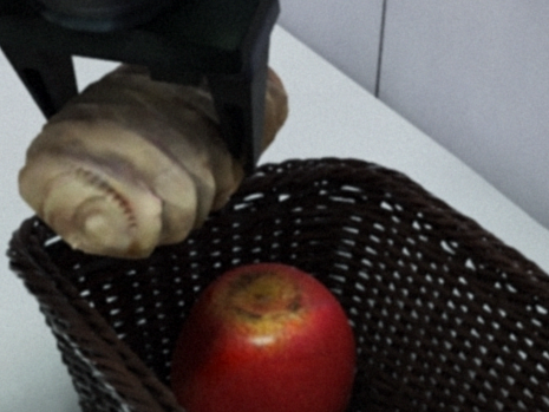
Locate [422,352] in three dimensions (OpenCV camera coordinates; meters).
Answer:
(0.065, 0.065, 0.637)

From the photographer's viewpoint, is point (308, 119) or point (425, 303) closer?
point (425, 303)

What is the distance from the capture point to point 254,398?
1.952 feet

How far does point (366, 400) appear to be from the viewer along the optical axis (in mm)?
663

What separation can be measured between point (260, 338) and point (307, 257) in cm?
9.7

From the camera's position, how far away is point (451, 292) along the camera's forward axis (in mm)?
631

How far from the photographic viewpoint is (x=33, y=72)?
1.838ft

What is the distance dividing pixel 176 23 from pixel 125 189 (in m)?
0.06

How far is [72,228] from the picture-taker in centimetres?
52.0

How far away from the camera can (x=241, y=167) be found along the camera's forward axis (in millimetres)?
565

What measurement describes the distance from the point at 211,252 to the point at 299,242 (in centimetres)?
4.7

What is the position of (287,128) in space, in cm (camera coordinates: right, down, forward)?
(0.9, -5.1, 95.1)

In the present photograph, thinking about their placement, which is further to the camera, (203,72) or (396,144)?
(396,144)

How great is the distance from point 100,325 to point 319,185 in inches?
6.88

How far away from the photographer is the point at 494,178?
2.905 feet

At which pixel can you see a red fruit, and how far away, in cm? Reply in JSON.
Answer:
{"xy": [256, 392], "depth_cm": 59.4}

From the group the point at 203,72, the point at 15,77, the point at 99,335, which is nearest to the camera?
the point at 203,72

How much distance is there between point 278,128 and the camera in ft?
2.02
